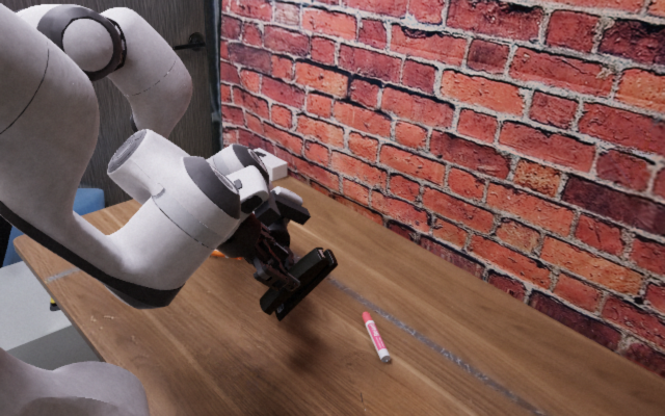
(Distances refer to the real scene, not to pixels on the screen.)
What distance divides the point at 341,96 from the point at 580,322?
2.431 ft

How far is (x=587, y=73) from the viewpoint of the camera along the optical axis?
0.891 m

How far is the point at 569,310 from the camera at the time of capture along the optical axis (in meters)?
1.066

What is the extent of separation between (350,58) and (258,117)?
16.84 inches

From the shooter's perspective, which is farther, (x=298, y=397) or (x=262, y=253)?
(x=298, y=397)

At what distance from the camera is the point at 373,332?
0.995 m

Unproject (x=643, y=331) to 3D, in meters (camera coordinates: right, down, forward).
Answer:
(0.580, 0.229, 0.971)

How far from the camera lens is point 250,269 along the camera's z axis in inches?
46.06

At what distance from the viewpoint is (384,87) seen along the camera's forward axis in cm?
119.7

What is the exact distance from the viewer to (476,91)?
3.423 feet

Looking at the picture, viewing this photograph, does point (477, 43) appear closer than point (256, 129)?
Yes

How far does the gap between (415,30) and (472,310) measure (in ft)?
1.969

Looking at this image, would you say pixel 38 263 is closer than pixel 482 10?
No

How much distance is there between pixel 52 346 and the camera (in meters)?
1.807

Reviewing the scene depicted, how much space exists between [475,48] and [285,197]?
471mm

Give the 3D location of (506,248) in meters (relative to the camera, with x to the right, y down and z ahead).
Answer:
(0.375, 0.086, 1.124)

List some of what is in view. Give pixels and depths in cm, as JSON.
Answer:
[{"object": "stapler", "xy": [321, 261], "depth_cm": 84.9}, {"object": "pink marker", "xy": [376, 340], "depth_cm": 97.7}]

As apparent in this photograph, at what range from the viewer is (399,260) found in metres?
1.234
